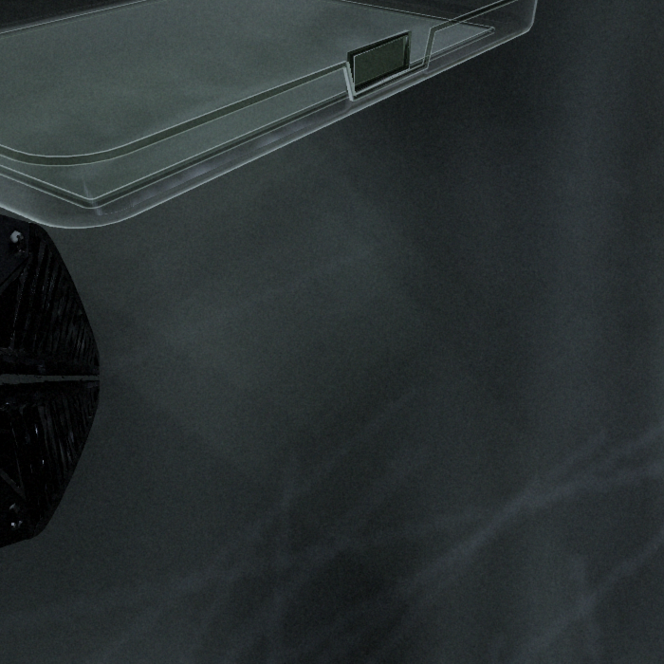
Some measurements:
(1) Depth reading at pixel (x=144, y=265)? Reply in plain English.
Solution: The camera is 29.4 cm from pixel (x=144, y=265).
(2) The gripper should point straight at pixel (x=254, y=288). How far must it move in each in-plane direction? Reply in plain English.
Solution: Move 0.8 cm right and 3.6 cm up.
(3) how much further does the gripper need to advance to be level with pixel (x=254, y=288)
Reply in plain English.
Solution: Close to 13.5 cm.
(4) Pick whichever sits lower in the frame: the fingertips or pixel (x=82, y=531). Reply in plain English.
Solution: Pixel (x=82, y=531) is lower in the frame.
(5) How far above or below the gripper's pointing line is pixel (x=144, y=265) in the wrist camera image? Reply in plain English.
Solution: I'd say 4.0 cm up.
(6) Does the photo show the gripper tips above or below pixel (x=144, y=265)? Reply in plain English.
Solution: The gripper tips appear below pixel (x=144, y=265) in the photo.
